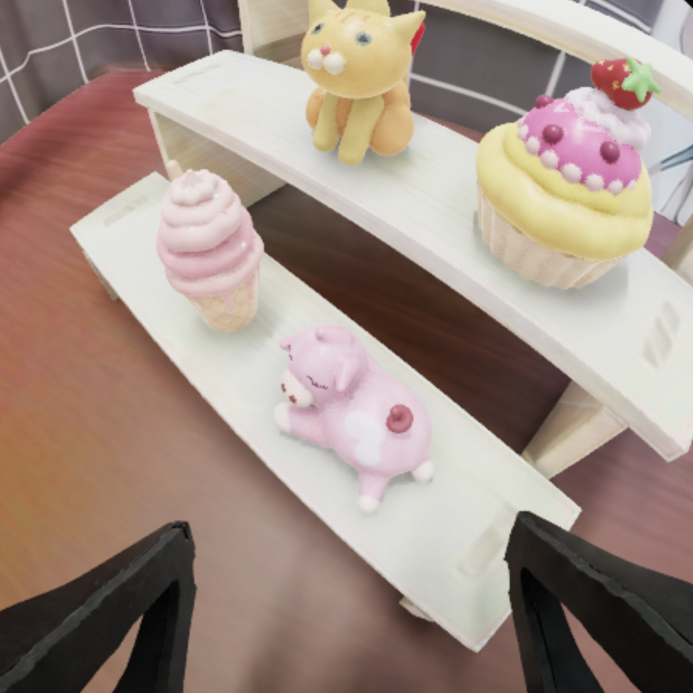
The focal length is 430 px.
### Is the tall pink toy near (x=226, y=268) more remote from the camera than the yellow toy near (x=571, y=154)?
yep

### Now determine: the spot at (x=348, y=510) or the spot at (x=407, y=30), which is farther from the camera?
the spot at (x=348, y=510)

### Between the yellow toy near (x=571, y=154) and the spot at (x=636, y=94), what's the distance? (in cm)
2.3 cm

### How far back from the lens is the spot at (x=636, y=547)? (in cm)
16.9 cm

